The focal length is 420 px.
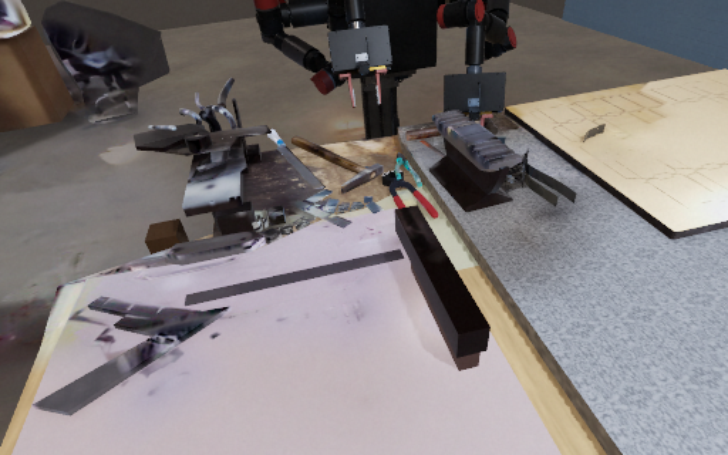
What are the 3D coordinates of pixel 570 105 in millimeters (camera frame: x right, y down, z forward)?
(582, -342, 1188)

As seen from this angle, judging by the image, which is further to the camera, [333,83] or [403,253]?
[333,83]

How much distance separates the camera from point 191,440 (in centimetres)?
55.5

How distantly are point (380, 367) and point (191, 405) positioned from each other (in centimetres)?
27.2

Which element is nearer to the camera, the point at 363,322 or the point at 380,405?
the point at 380,405

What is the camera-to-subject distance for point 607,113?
1131 millimetres

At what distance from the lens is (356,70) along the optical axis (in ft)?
3.291

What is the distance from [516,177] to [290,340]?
0.594 meters

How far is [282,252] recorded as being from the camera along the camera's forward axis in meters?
0.849

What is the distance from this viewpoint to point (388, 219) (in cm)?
90.6

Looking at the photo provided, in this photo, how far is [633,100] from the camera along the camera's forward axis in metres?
1.183

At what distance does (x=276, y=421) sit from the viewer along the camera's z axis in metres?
0.565

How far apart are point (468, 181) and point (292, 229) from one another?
0.393 m

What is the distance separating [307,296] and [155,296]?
11.29 inches

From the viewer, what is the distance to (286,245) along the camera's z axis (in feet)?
2.841

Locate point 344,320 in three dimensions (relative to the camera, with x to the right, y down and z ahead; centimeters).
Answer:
(-3.2, 15.3, 69.4)

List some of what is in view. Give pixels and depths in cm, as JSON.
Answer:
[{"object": "dark grey metal strips", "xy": [164, 329], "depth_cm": 69.8}, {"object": "long black block", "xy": [454, 303], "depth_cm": 59.5}, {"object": "flat grey strip", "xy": [276, 279], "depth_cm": 78.5}, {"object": "red handled cutter", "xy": [395, 184], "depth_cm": 99.5}, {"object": "metal machine", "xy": [226, 169], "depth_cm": 95.4}, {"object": "hammer", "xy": [337, 159], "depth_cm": 111.1}]

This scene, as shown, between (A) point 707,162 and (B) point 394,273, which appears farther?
(A) point 707,162
